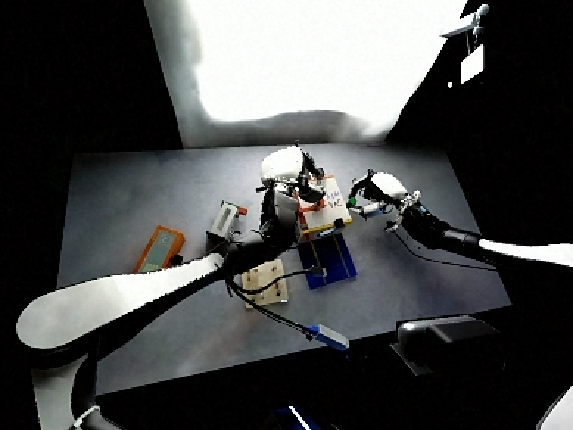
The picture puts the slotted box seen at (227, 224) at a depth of 0.750 metres.
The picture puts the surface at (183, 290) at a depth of 0.373 metres.
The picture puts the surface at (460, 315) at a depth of 0.292 metres.
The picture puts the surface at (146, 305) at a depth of 0.328 metres.
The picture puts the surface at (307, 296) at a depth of 0.756 metres.
